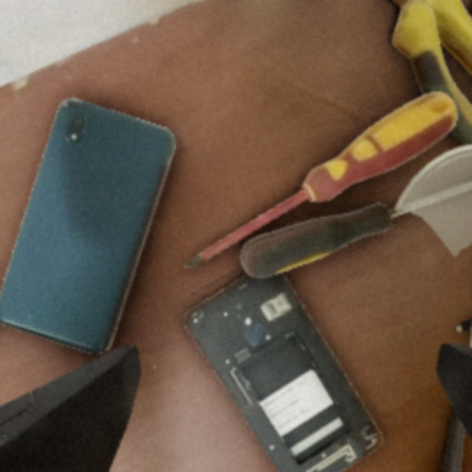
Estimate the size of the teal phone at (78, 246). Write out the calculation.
Physical size ≈ 14.2 cm
Edge pixels: (48, 339), (121, 114)
Size in the image = √((121 - 48)² + (339 - 114)²) = 237 px
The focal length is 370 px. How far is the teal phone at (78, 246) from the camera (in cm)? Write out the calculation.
Distance = focal length × physical size / size in the image = 370 × 14.2 / 237 = 22.2 cm
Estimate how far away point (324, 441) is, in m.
0.24
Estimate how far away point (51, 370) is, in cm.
23.3
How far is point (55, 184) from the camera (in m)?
0.22
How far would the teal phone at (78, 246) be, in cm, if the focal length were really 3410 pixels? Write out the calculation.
Distance = focal length × physical size / size in the image = 3410 × 14.2 / 237 = 204.3 cm
